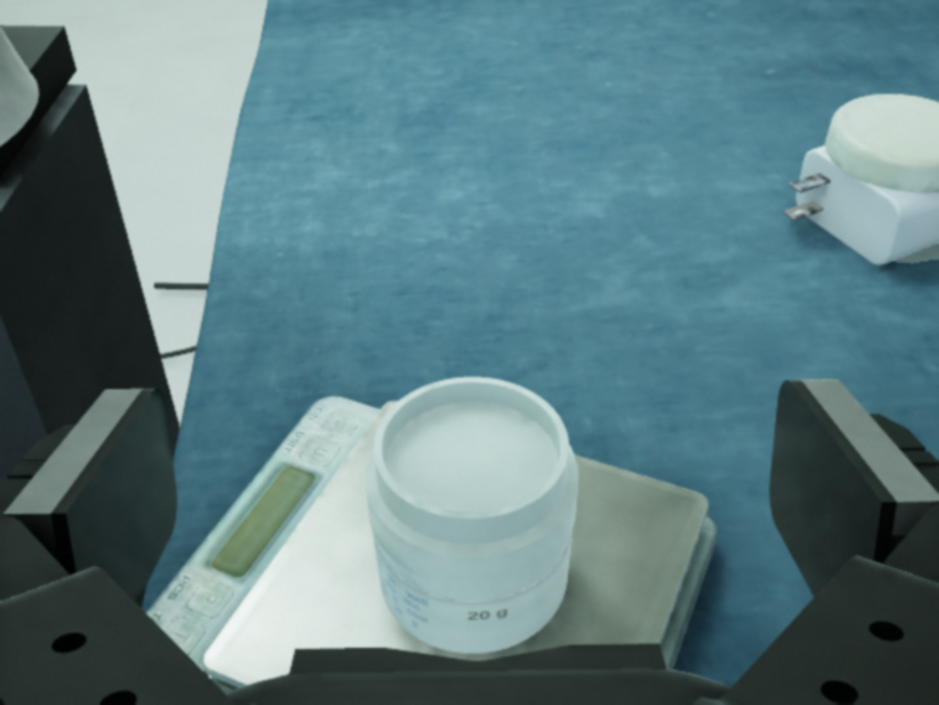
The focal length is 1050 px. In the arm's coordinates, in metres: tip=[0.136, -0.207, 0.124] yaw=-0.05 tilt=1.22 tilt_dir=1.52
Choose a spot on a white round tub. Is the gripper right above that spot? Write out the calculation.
White round tub: pixel (430, 491)
Spot straight below the gripper: below the picture
Gap right in the picture ≈ -0.009 m
Gap up in the picture ≈ 0.048 m
Picture right, in the arm's axes = (cos(yaw), sin(yaw)) = (cos(-0.05), sin(-0.05)) = (0.999, -0.050)
Picture up, in the arm's axes = (-sin(yaw), cos(yaw)) = (0.050, 0.999)
Move = gap right · picture right + gap up · picture up = -0.009 · (0.999, -0.050) + 0.048 · (0.050, 0.999) = (-0.007, 0.048) m
Goal = tip + move = (0.136, -0.207) + (-0.007, 0.048) = (0.129, -0.159) m
Distance to move = √((-0.007)² + 0.048²) = 0.049 m
Lined up (within 0.02 m)? 0.049 ≥ 0.02, so no
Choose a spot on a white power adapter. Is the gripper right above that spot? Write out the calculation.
White power adapter: pixel (831, 203)
Spot straight below the gripper: below the picture
Gap right in the picture ≈ 0.141 m
Gap up in the picture ≈ 0.233 m
Picture right, in the arm's axes = (cos(yaw), sin(yaw)) = (cos(-0.05), sin(-0.05)) = (0.999, -0.050)
Picture up, in the arm's axes = (-sin(yaw), cos(yaw)) = (0.050, 0.999)
Move = gap right · picture right + gap up · picture up = 0.141 · (0.999, -0.050) + 0.233 · (0.050, 0.999) = (0.153, 0.226) m
Goal = tip + move = (0.136, -0.207) + (0.153, 0.226) = (0.289, 0.019) m
Distance to move = √(0.153² + 0.226²) = 0.273 m
Lined up (within 0.02 m)? 0.273 ≥ 0.02, so no
